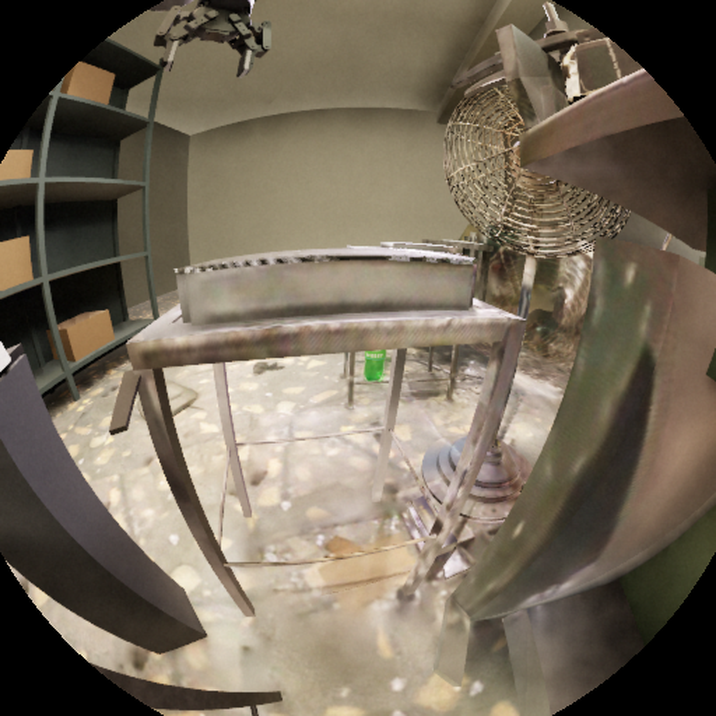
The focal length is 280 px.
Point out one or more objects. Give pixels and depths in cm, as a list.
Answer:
- standing fan (561,216): 47.7 cm

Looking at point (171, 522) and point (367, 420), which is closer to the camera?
point (171, 522)

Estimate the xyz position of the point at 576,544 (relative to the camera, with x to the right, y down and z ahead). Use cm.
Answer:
(25.4, 21.7, 20.2)

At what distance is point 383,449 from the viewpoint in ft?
2.19

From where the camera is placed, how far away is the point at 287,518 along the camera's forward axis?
0.67 meters

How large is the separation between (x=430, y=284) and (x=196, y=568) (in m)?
0.79

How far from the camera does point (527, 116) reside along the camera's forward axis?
17.3 cm

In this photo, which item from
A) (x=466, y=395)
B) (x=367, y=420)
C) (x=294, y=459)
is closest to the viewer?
(x=294, y=459)

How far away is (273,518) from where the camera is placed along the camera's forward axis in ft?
2.19

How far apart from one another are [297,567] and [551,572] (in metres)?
0.55

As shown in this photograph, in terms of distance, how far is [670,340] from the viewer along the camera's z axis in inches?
4.17

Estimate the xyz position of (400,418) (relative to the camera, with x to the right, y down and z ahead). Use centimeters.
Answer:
(17.4, 24.9, 112.0)

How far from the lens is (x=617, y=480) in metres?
0.16

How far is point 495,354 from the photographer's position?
28.2 centimetres

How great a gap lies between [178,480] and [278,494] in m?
0.58

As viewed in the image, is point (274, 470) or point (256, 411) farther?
point (256, 411)

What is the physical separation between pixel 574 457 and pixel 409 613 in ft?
1.73

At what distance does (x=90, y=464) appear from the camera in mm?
687
